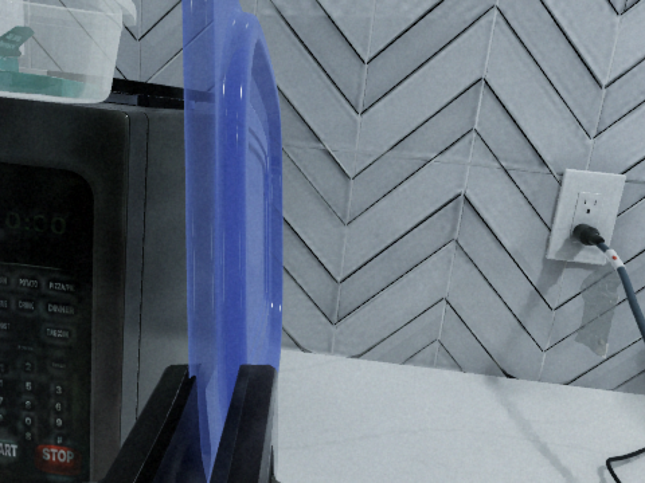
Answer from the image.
Q: Which one is deeper in the image, the wall socket at pixel (x=575, y=199) or the blue plastic lid at pixel (x=222, y=246)?
1. the wall socket
2. the blue plastic lid
A: 1
Q: How much distance lies between the blue plastic lid at pixel (x=222, y=246) and the spot at pixel (x=418, y=75), point to point?
1. 64 centimetres
2. 423 centimetres
3. 225 centimetres
4. 120 centimetres
A: 1
Q: Distance from the spot at pixel (x=519, y=99) to the wall socket at pixel (x=575, y=199)?
1. 10 centimetres
2. 15 centimetres
A: 2
Q: Give me the direct distance from the spot at pixel (x=183, y=226) to the spot at pixel (x=347, y=388).
1. 36 centimetres
2. 72 centimetres
A: 1
Q: Estimate depth: the spot at pixel (x=143, y=227).
1. 67 centimetres
2. 142 centimetres
3. 301 centimetres
4. 32 centimetres
A: 4
Q: Between the spot at pixel (x=425, y=193) and the spot at pixel (x=143, y=227), what's the distance?
1. 46 centimetres
2. 75 centimetres
A: 1
Q: Is the camera more than 100 centimetres away from the spot at pixel (x=149, y=78)?
1. Yes
2. No
A: 2
